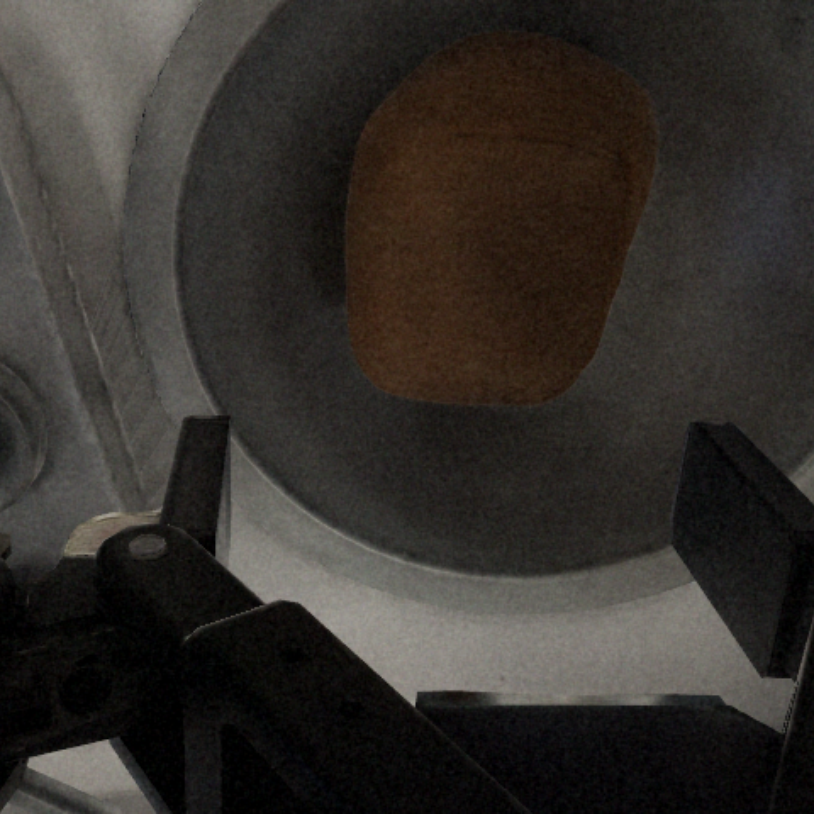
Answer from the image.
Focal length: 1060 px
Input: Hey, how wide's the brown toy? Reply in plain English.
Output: To grasp the brown toy, the gripper must open about 5.6 cm.
